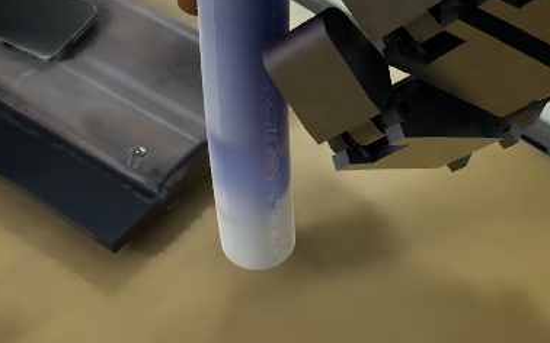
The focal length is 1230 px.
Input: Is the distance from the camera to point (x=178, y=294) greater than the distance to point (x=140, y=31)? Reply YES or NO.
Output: NO
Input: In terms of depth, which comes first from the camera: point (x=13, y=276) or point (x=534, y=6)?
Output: It's point (x=534, y=6).
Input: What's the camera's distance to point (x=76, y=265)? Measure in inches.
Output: It's about 21.6 in away.
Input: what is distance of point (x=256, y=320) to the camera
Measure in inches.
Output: Estimated at 20.7 in.
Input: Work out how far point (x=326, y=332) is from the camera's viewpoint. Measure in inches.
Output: Roughly 20.5 in.
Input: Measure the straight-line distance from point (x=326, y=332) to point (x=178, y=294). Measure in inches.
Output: Approximately 2.7 in.
